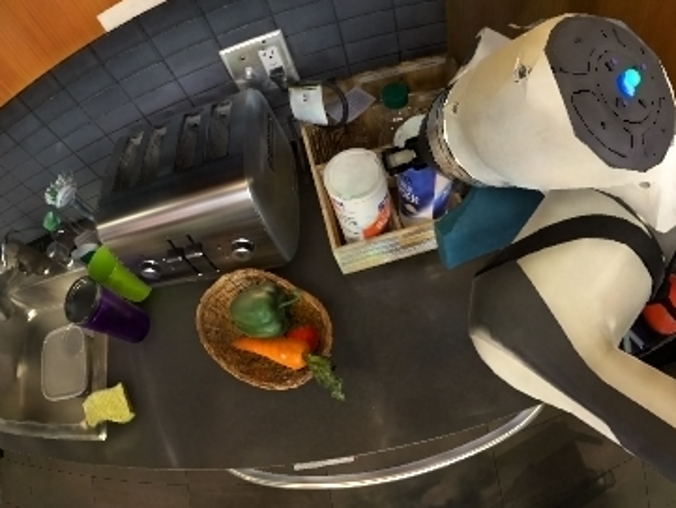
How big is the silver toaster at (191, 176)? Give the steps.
Physical size ≈ 28.1 cm
Opposite edges: (179, 114), (211, 279)
Apparent size = √((211 − 179)² + (279 − 114)²) = 168 px
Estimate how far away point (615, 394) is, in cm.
11.2
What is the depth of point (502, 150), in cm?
16.4
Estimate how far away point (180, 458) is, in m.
0.501
